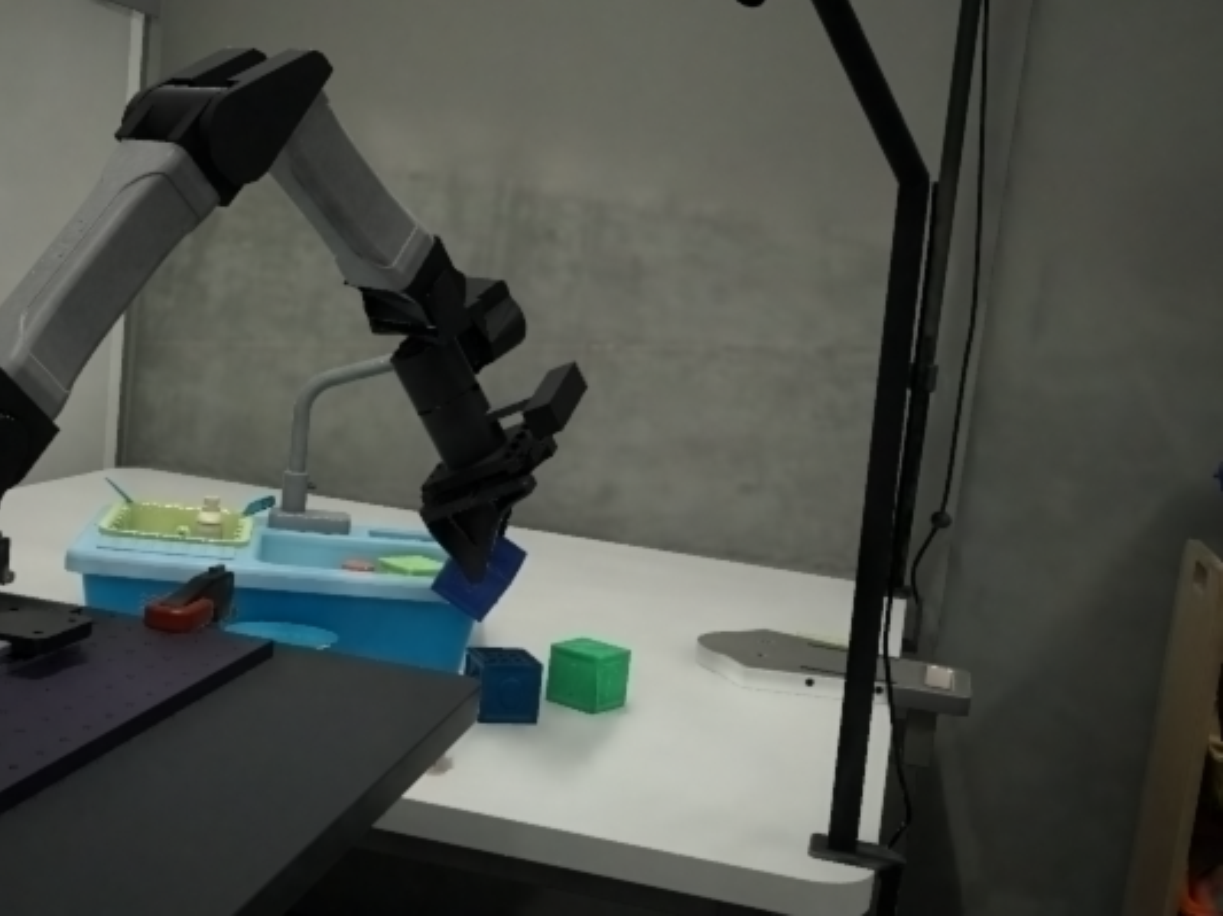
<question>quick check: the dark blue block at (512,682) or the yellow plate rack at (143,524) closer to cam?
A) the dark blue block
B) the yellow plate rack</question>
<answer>A)</answer>
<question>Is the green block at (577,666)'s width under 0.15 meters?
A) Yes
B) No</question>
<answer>A)</answer>
